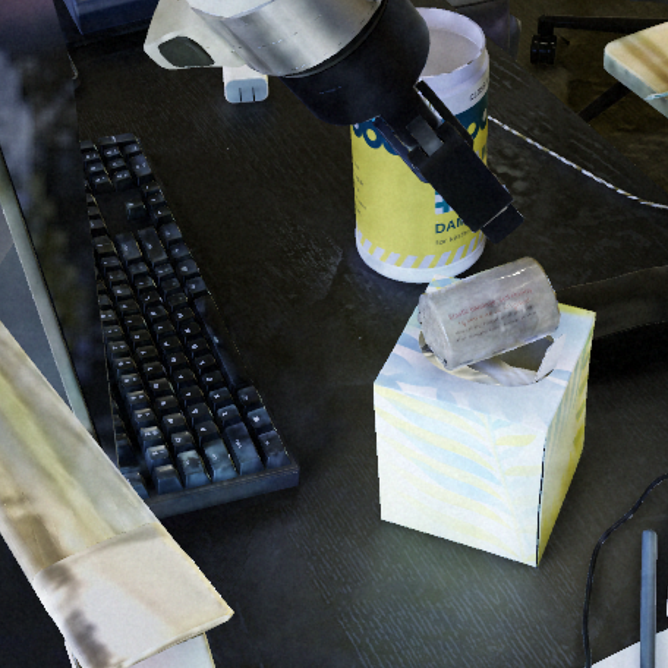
1. Estimate the true distance between the blue pen located at 646,572 and the black monitor located at 3,158.
Approx. 484 mm.
2. Estimate the true distance between the spot at 585,435 and the spot at 334,427.
Approx. 179 mm.
3. Estimate the true distance between the spot at 372,207 and the spot at 3,202.
Approx. 453 mm.
4. Estimate the true distance between the spot at 482,554 and the spot at 271,245.
Approx. 362 mm.
5. Does the camera see the black monitor located at 3,158 from a shorter distance than the blue pen located at 646,572? Write 1 for yes and 0 for no.
1
6. closer one? the spot at 3,202 / the spot at 271,245
The spot at 3,202.
7. Is the spot at 372,207 farther from the camera than the spot at 601,129? Write 1 for yes and 0 for no.
0
8. Give me the depth of the spot at 482,554.
Approx. 892 mm.
